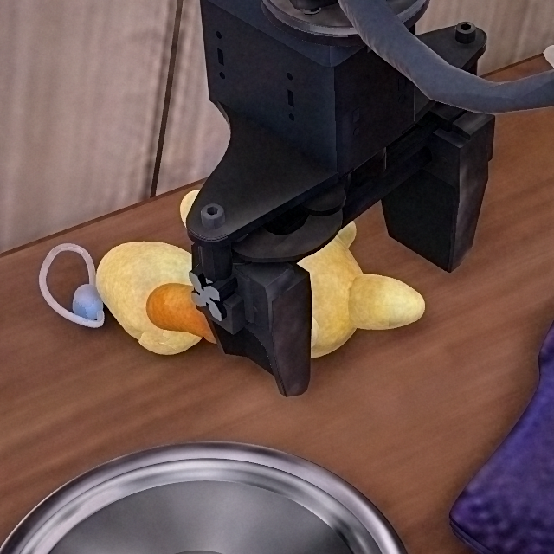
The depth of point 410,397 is 18.6 in.
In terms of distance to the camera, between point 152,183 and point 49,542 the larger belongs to point 152,183.
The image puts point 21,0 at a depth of 18.5 in.
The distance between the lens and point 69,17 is 18.9 in.
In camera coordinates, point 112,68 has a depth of 19.7 in.
